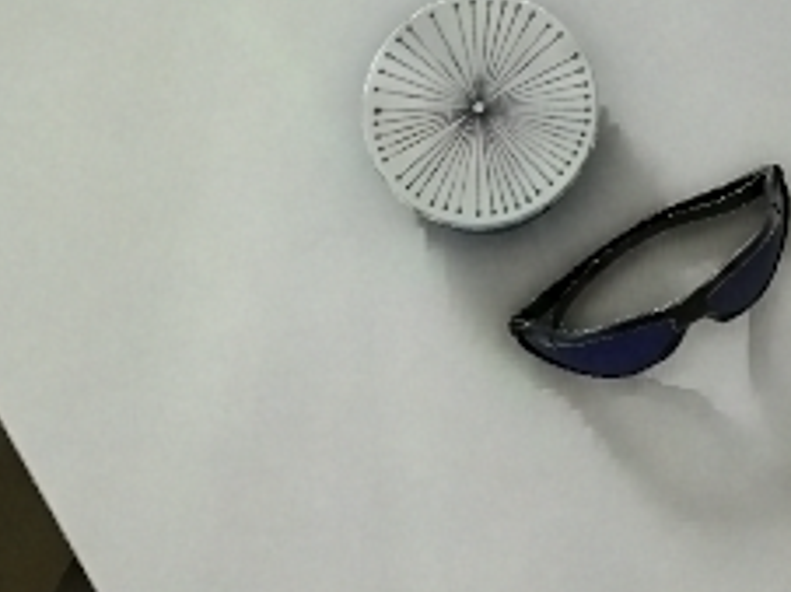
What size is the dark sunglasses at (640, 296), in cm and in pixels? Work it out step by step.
Real size ≈ 12.8 cm
Opposite edges: (539, 357), (790, 209)
Apparent size = √((790 − 539)² + (357 − 209)²) = 291 px
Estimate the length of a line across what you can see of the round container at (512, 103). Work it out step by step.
Real size ≈ 10.4 cm
Opposite edges: (361, 110), (598, 110)
Apparent size = 598 − 361 = 237 px
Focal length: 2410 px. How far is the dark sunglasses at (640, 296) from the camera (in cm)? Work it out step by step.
Depth = focal length × real size ÷ apparent size = 2410 × 12.8 ÷ 291 = 106.0 cm
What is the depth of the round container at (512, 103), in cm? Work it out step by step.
Depth = focal length × real size ÷ apparent size = 2410 × 10.4 ÷ 237 = 105.8 cm
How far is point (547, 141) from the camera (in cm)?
105.2
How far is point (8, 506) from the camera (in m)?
1.360
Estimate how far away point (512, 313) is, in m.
1.082
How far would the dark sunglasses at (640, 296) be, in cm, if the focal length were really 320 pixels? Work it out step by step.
Depth = focal length × real size ÷ apparent size = 320 × 12.8 ÷ 291 = 14.1 cm
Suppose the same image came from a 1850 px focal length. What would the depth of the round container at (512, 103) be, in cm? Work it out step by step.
Depth = focal length × real size ÷ apparent size = 1850 × 10.4 ÷ 237 = 81.2 cm
